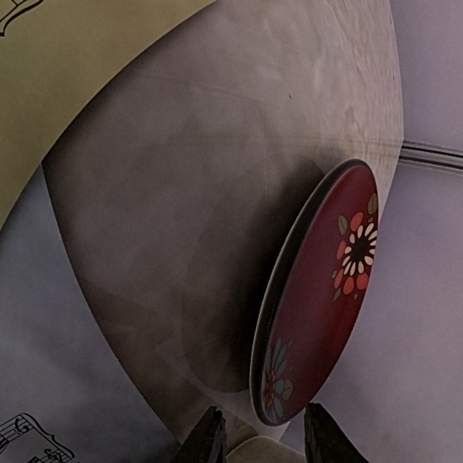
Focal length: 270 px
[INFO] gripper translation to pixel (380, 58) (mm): right by 112 / up by 192 / forward by 182
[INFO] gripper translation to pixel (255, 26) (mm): left by 3 / up by 135 / forward by 29
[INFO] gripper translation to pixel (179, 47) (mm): left by 21 / up by 118 / forward by 5
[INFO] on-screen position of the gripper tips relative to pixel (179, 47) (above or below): below
